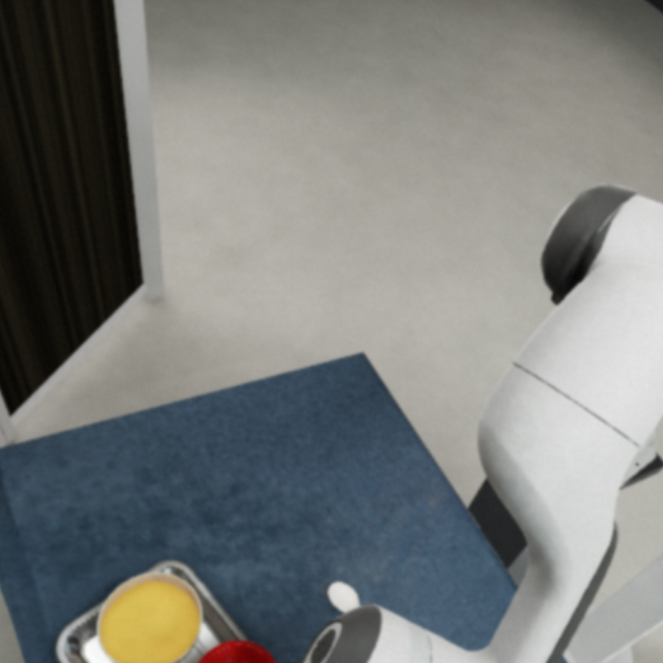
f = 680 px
The bowl at (135,618) appears at a camera distance of 78 cm.
The point at (58,547) appears at a camera distance of 87 cm.
The point at (38,632) appears at a camera distance of 79 cm.
The point at (58,112) appears at a camera distance of 154 cm.
The point at (85,154) appears at a camera distance of 167 cm.
The point at (583,243) appears at a camera distance of 52 cm.
